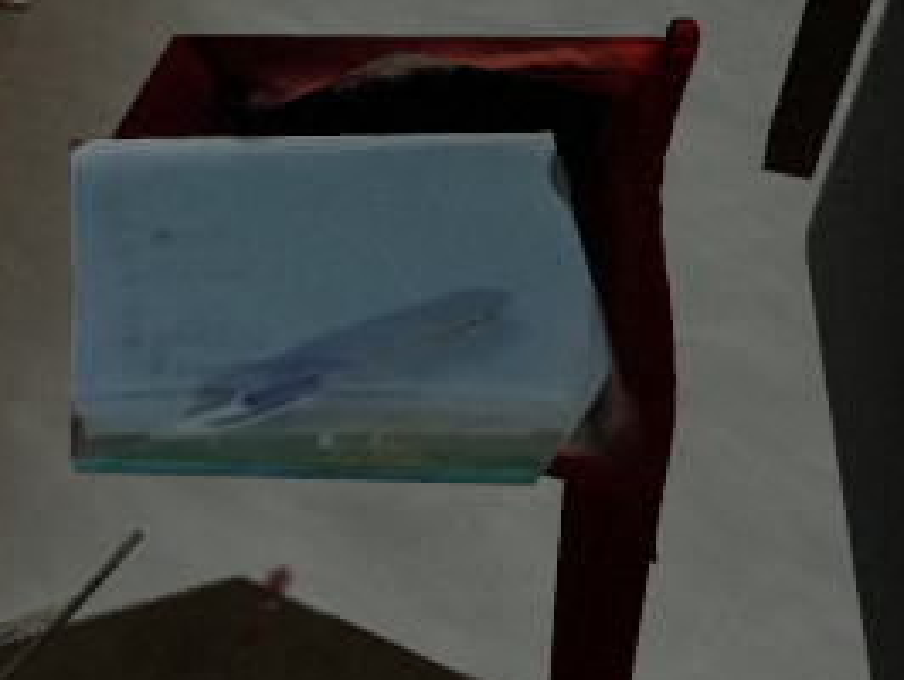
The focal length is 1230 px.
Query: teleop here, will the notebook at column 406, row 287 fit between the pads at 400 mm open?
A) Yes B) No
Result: A
